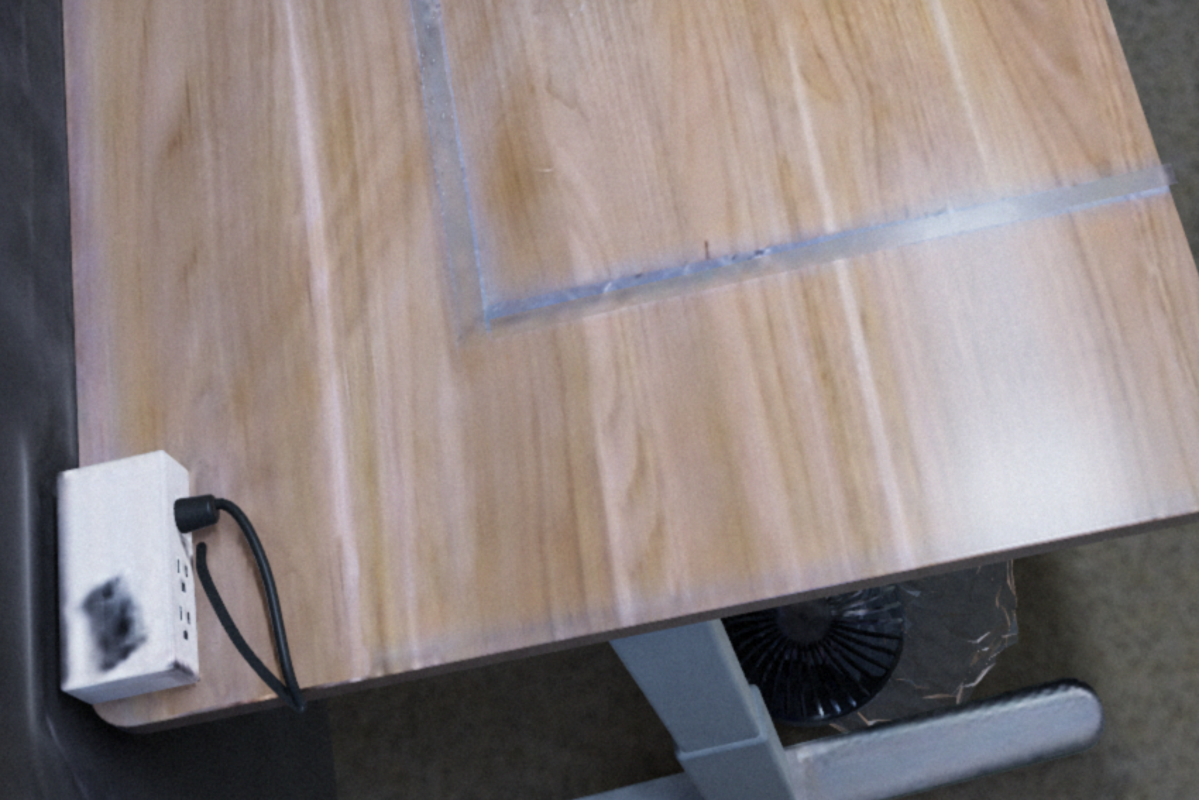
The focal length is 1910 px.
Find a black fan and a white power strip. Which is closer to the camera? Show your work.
Black fan: at (799, 687), depth ≈ 189.6 cm
White power strip: at (137, 521), depth ≈ 117.7 cm
Depths: 117.7 < 189.6
Answer: white power strip
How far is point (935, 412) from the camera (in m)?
1.188
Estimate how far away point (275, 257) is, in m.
1.300
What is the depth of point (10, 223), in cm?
121.0
